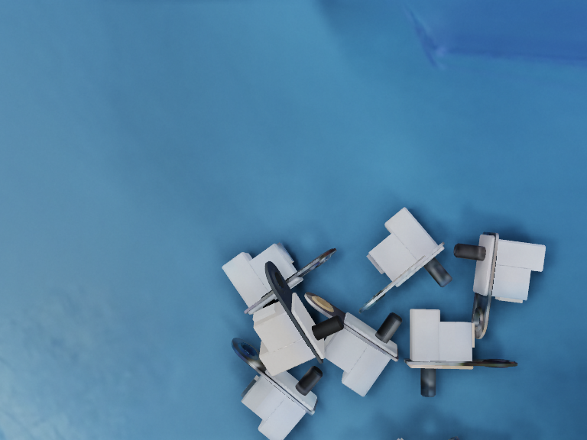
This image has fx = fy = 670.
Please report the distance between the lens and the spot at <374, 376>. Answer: 25.3 centimetres
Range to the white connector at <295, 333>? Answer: 24.3 centimetres
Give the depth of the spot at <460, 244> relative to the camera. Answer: 25.3 centimetres
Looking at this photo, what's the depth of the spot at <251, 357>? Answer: 25.7 centimetres
